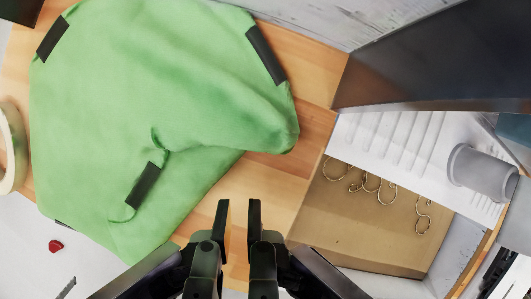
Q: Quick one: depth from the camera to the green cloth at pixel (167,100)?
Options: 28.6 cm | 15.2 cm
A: 15.2 cm
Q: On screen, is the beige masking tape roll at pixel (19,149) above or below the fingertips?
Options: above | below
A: above
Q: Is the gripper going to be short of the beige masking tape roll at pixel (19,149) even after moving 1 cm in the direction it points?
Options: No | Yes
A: Yes
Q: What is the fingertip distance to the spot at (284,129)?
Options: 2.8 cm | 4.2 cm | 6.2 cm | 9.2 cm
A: 6.2 cm
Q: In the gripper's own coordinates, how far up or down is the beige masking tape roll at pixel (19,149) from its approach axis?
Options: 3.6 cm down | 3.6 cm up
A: 3.6 cm up
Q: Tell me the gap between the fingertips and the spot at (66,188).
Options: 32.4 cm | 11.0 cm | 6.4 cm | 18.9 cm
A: 18.9 cm
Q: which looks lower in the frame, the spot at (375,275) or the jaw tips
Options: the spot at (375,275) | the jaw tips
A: the spot at (375,275)
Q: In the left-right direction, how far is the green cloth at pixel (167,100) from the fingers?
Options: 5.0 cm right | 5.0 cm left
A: 5.0 cm left
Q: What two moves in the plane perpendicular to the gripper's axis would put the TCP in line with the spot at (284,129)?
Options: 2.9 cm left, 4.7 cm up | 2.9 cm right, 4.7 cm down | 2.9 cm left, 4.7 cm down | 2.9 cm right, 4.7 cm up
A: 2.9 cm right, 4.7 cm up
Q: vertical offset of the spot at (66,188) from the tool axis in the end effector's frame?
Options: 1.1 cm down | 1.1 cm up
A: 1.1 cm down
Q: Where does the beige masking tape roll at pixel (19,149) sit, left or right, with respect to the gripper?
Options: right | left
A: left
